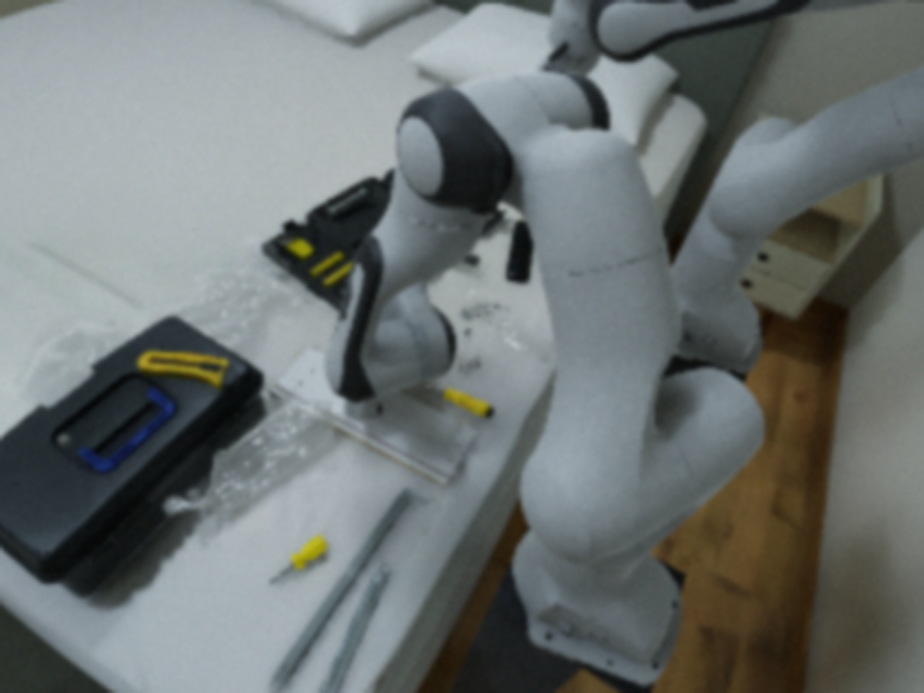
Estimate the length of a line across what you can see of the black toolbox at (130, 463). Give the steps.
Actual size ≈ 20.3 cm
Endpoints: (64, 397), (167, 500)
Size in pixels = √((167 − 64)² + (500 − 397)²) = 146 px
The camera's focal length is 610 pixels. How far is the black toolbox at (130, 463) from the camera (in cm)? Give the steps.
Depth = focal length × actual size / size in pixels = 610 × 20.3 / 146 = 84.8 cm
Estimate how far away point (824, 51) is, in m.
1.77
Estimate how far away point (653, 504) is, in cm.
49.5
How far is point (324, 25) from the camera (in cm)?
190.2
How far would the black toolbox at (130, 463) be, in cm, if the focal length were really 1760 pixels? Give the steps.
Depth = focal length × actual size / size in pixels = 1760 × 20.3 / 146 = 244.7 cm
